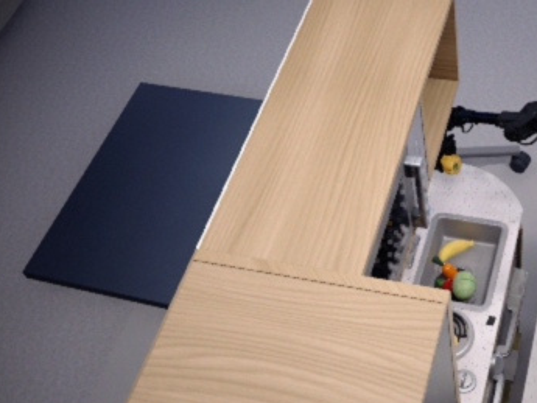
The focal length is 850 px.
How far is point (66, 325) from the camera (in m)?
2.72
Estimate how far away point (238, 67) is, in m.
3.33
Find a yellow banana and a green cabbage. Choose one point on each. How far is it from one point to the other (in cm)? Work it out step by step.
Yellow banana: pixel (452, 248), depth ≈ 209.4 cm
Green cabbage: pixel (459, 285), depth ≈ 197.7 cm
Gap across the image ≈ 8.4 cm
Depth gap = 209.4 - 197.7 = 11.7 cm
Distance = √(gap across the image² + depth gap²) = √(8.4² + 11.7²) = 14.4 cm
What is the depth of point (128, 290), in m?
2.72
